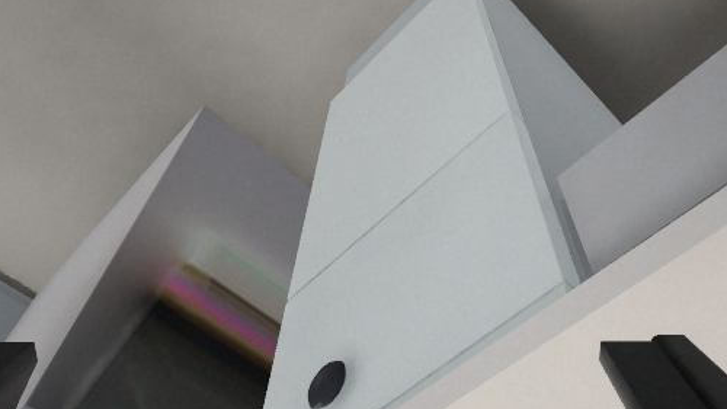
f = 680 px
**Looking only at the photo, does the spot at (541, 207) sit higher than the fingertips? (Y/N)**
Y

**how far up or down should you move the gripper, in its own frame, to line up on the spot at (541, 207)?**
down 3.5 cm

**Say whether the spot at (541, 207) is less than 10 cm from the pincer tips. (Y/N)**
N

